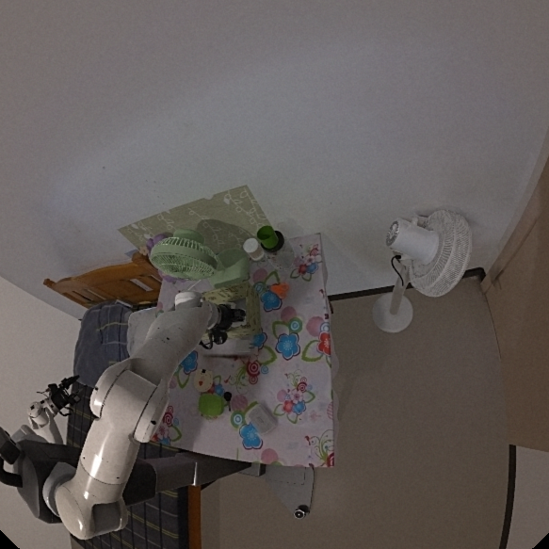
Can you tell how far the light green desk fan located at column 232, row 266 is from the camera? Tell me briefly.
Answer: It's roughly 98.4 cm from the lens.
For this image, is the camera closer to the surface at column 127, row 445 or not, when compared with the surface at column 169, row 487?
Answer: Yes
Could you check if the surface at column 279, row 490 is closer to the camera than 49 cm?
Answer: No
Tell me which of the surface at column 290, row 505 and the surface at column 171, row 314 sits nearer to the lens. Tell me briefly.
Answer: That's the surface at column 171, row 314.
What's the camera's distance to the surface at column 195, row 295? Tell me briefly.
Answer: 62.8 cm.
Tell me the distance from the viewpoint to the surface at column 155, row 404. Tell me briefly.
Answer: I'd say 33.2 cm.
